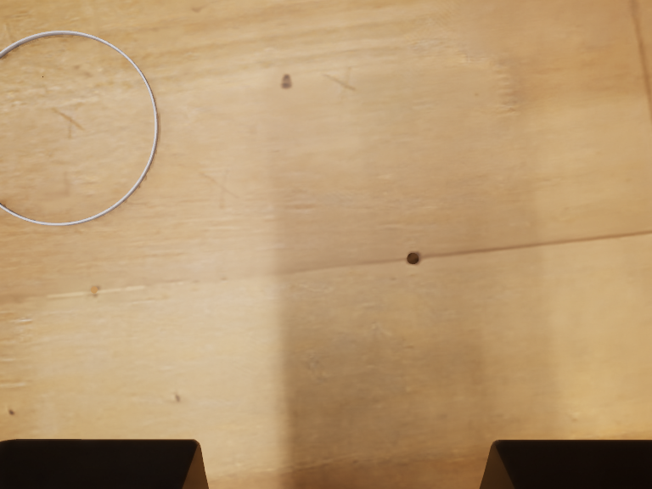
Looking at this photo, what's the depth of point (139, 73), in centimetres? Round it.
Somewhere near 23 centimetres.
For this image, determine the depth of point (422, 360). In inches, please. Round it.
Looks like 9 inches.
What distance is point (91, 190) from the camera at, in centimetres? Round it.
I'd estimate 23 centimetres.
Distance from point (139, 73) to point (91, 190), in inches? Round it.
2 inches
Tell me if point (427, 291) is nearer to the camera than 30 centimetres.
Yes.
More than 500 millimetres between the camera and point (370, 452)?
No.
